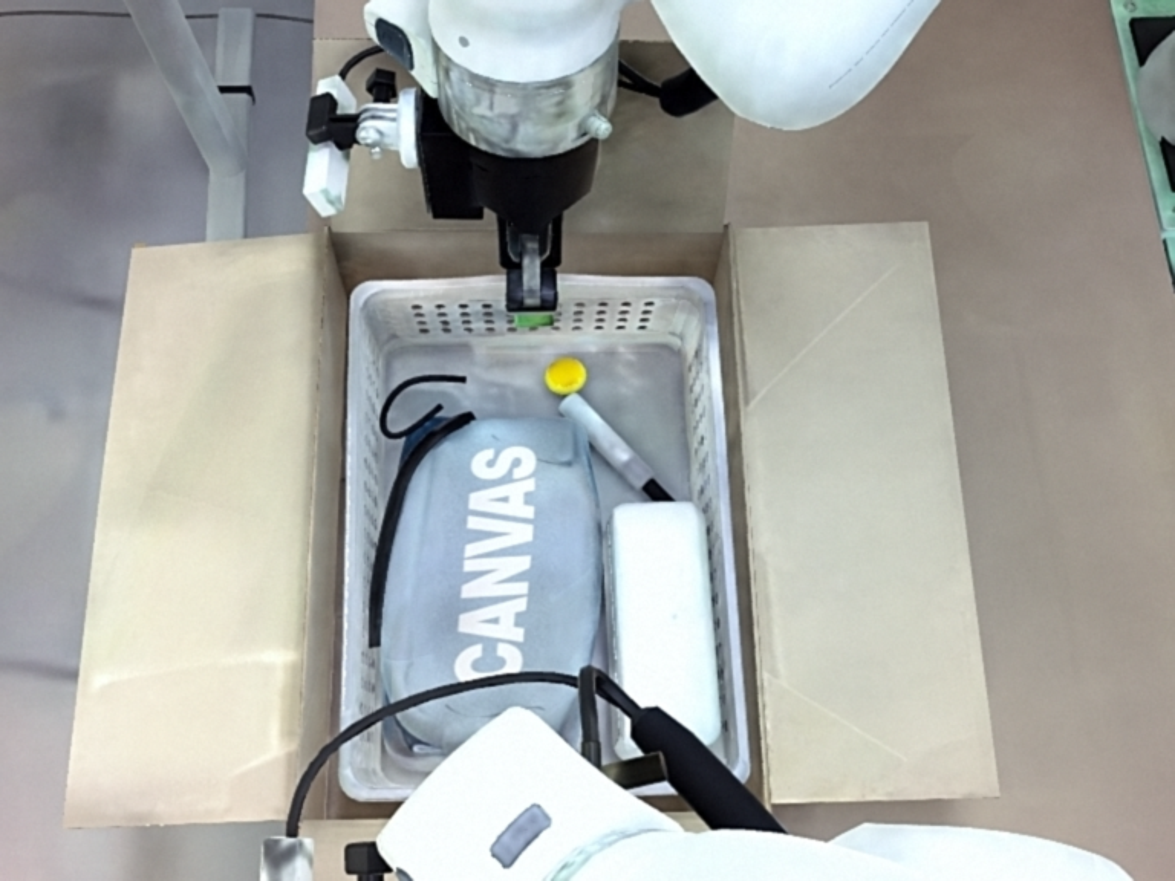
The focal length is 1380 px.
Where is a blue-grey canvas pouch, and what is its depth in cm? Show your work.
Location: (461, 562)
Opposite edges: (378, 540), (602, 540)
Apparent span = 602 − 378 = 224 px
True span ≈ 12.7 cm
Distance from the camera = focal length × true span / apparent span = 1380 × 12.7 / 224 = 78.2 cm
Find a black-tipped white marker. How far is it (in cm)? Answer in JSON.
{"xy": [579, 410], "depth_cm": 83.8}
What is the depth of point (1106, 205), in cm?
97.1
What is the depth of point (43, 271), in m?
1.920
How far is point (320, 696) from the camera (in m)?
0.783
